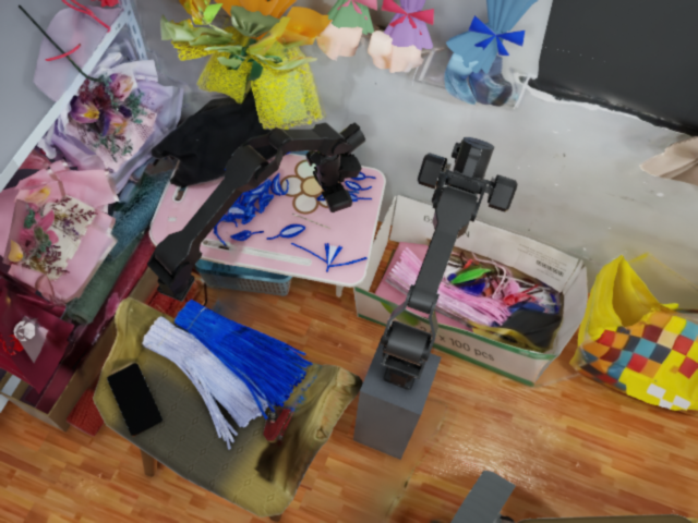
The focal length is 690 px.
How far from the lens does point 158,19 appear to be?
5.873 ft

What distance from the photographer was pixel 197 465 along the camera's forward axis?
4.786ft

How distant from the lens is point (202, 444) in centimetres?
147.7

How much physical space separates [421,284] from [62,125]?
1061 mm

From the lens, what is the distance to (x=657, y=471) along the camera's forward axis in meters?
1.90

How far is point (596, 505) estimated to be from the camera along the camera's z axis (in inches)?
73.19

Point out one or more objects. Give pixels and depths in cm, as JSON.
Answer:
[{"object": "white cardboard box", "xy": [478, 242], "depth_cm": 208.9}, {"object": "pink fuzzy strips", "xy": [457, 300], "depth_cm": 206.8}, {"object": "yellow mesh bouquet wrap", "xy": [292, 76], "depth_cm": 173.5}, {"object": "olive yellow seat", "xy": [257, 460], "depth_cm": 147.2}, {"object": "pink wrapped bouquet", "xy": [49, 210], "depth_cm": 169.7}]

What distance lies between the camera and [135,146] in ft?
6.01

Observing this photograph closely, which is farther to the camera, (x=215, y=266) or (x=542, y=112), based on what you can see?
(x=215, y=266)

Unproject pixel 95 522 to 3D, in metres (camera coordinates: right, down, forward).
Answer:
(-0.659, 0.679, 1.807)

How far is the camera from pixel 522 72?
1.49 meters

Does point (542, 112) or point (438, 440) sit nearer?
point (542, 112)

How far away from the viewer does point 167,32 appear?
1502 mm

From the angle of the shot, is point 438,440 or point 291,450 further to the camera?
point 438,440

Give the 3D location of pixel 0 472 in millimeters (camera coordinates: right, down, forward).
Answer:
(-932, 564, 1858)

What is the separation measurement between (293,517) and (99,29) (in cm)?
131.8

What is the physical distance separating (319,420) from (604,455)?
0.90 metres

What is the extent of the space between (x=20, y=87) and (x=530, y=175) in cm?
124.7
